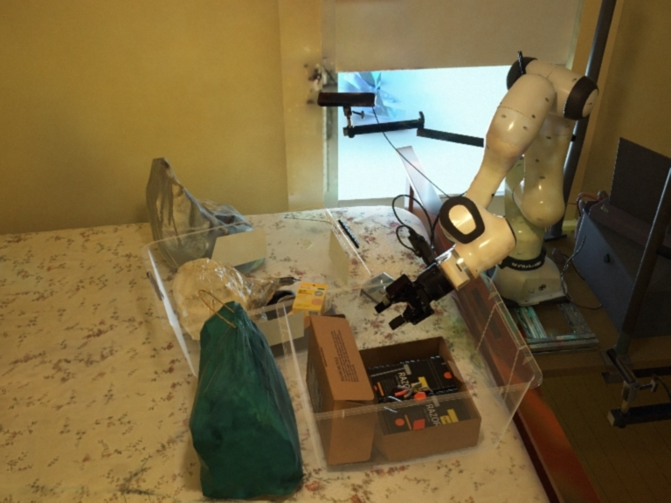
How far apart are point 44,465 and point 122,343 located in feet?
1.37

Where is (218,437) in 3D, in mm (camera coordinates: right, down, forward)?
(-240, 382, 1514)

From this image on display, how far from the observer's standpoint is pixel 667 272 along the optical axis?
79.05 inches

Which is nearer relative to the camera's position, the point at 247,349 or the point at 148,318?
the point at 247,349

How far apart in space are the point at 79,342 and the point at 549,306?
4.460 feet

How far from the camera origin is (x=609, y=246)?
210.4 centimetres

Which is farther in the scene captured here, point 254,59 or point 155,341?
point 254,59

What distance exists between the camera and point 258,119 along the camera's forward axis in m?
2.61

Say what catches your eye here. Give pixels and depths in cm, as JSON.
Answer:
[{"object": "cream plastic bag", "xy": [247, 288], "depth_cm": 195.7}, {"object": "dark green bag", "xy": [232, 399], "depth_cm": 151.7}]

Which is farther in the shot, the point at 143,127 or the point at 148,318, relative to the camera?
the point at 143,127

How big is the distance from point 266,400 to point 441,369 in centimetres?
50.1

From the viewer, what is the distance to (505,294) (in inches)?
83.85

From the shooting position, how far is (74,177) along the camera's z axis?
2675mm

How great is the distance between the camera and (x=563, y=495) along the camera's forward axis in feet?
5.05

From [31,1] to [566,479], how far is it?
6.736 feet

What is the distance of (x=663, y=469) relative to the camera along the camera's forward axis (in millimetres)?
2611

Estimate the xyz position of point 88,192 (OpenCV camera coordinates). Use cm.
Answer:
(-91.2, -21.8, 271.7)

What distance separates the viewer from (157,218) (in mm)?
2119
